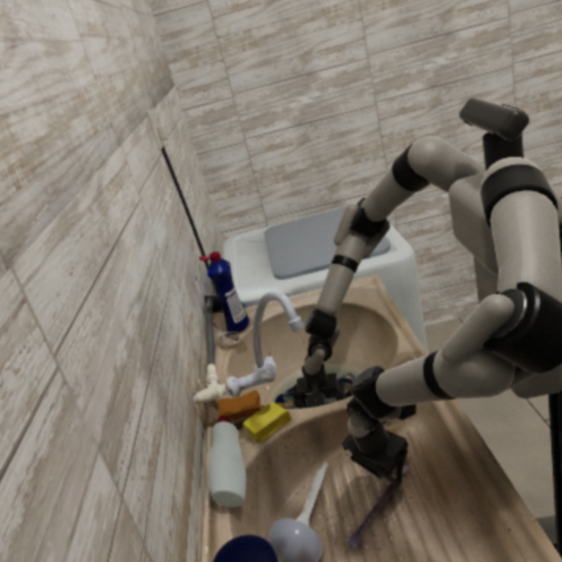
What's the actual width across the pale green bottle at (219, 475)?
(A) 12.8 centimeters
(B) 6.9 centimeters
(B)
When you look at this picture and think about how far things are from the camera, which would you say is nearer, the blue bottle at (227, 300) or the grey tap spout?
(A) the grey tap spout
(B) the blue bottle
(A)
